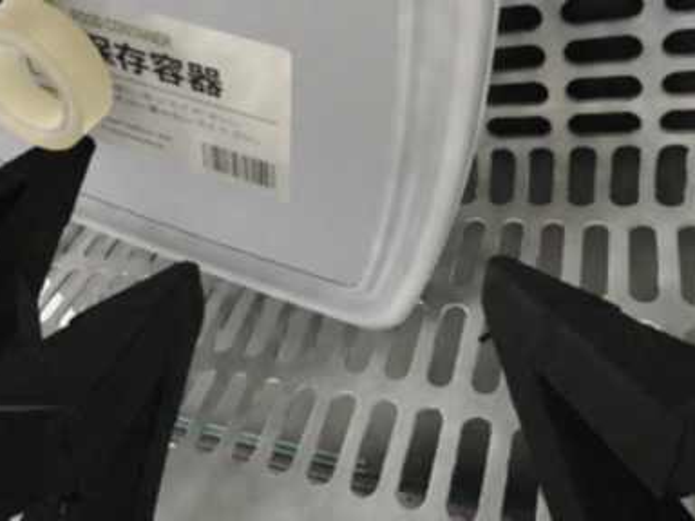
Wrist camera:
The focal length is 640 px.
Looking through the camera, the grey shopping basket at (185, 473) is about 22.5 centimetres away.
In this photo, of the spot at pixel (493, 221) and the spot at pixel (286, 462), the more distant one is the spot at pixel (286, 462).
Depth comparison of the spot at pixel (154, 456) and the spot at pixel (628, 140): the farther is the spot at pixel (628, 140).
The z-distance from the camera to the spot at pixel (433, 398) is 21.5 centimetres.
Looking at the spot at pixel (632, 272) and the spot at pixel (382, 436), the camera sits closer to the spot at pixel (632, 272).
